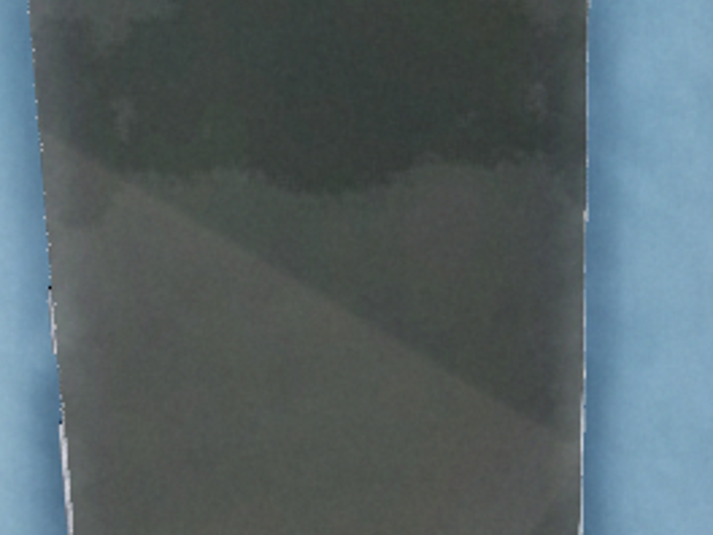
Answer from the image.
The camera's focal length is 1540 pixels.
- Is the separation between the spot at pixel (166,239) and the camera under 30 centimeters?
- yes
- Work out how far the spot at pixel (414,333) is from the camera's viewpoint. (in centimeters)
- It's 21.1 centimeters away.
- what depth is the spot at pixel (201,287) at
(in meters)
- Roughly 0.209 meters from the viewpoint.
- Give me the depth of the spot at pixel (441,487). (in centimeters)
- Approximately 21.8 centimeters.
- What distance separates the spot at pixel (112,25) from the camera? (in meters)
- Estimated at 0.197 meters.
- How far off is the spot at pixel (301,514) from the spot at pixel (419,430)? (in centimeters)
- 2.1 centimeters or so.
